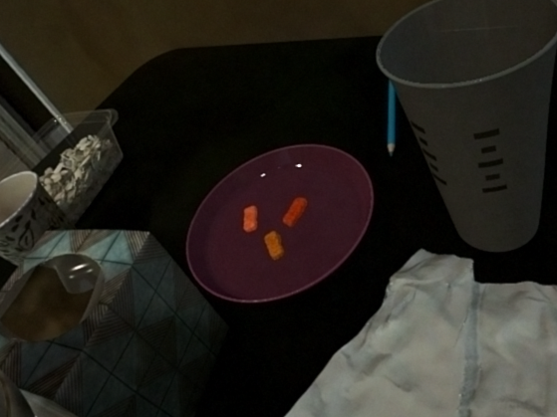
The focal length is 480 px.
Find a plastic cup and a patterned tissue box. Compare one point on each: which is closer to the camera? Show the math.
Plastic cup: pixel (489, 76), depth ≈ 23.6 cm
Patterned tissue box: pixel (136, 375), depth ≈ 31.0 cm
Comparison: 23.6 < 31.0
Closer: plastic cup
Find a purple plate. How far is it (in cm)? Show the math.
Location: (309, 252)
Edge pixels: (190, 269), (370, 179)
Apparent size = √((370 − 190)² + (269 − 179)²) = 201 px
True size ≈ 18.8 cm
Depth = focal length × true size ÷ apparent size = 480 × 18.8 ÷ 201 = 44.9 cm
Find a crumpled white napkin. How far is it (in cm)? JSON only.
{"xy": [471, 405], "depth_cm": 28.8}
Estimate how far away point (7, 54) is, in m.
1.37
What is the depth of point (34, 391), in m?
0.27
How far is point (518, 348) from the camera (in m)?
0.30
